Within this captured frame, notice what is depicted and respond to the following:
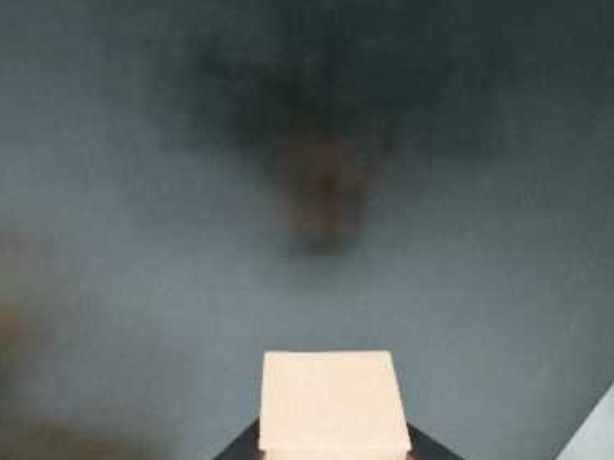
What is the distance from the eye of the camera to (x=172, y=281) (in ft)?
0.66

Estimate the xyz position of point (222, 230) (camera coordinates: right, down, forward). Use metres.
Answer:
(-0.028, 0.001, 0.193)

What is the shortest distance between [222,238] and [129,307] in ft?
0.15

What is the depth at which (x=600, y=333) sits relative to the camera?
215 mm

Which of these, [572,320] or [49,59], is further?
[572,320]

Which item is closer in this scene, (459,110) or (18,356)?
(459,110)

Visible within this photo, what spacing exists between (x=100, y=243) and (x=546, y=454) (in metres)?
0.20

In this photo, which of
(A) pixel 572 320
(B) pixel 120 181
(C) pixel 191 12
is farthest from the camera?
(A) pixel 572 320

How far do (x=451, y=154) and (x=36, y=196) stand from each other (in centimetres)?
13.4

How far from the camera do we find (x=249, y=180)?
18.5cm

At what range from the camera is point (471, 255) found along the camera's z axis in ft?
0.65

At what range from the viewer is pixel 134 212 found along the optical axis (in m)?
0.19

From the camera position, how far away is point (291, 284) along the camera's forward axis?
0.666ft

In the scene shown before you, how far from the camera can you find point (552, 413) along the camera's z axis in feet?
0.77

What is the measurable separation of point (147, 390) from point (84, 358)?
2.8cm

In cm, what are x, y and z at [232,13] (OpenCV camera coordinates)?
(-2.1, -5.9, 16.2)

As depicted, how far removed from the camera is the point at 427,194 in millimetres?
188
